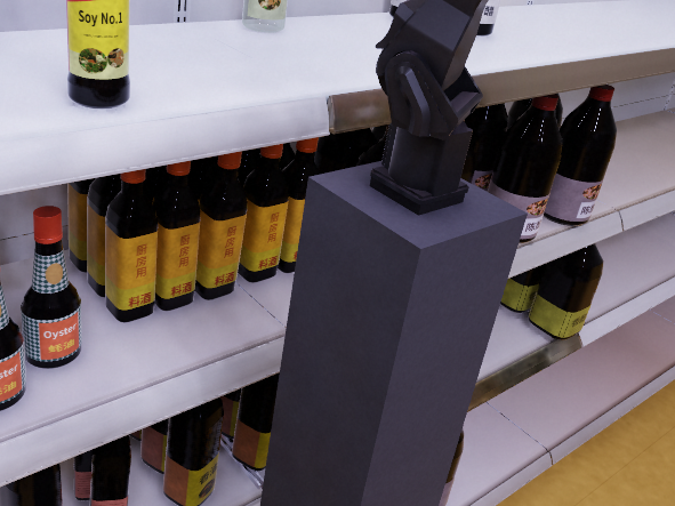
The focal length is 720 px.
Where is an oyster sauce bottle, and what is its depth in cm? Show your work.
Position in the image: (56, 330)
Opposite edges: (20, 305), (80, 303)
Apparent size = sqrt((80 - 20)^2 + (305 - 303)^2) = 60 px
Real size ≈ 7.0 cm
Distance = focal length * real size / apparent size = 720 * 7.0 / 60 = 84.0 cm
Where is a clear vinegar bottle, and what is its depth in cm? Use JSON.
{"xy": [258, 16], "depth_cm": 108.6}
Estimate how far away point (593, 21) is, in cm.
153.7
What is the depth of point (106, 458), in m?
0.990
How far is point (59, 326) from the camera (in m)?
0.869
